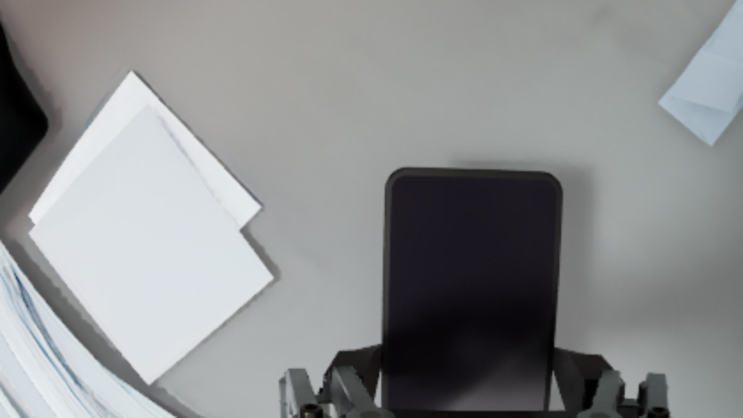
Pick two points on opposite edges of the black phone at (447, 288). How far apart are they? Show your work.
Physical span ≈ 6.8 cm
Endpoints: (383, 287), (557, 292)
Apparent span = √((557 - 383)² + (292 - 287)²) = 174 px
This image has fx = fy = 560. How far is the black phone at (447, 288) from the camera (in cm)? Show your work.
Depth = focal length · physical span / apparent span = 560 · 6.8 / 174 = 21.9 cm
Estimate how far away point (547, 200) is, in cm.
21.5
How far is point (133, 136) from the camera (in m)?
0.261
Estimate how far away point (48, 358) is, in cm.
25.4
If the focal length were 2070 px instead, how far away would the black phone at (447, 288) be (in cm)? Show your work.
Depth = focal length · physical span / apparent span = 2070 · 6.8 / 174 = 80.9 cm
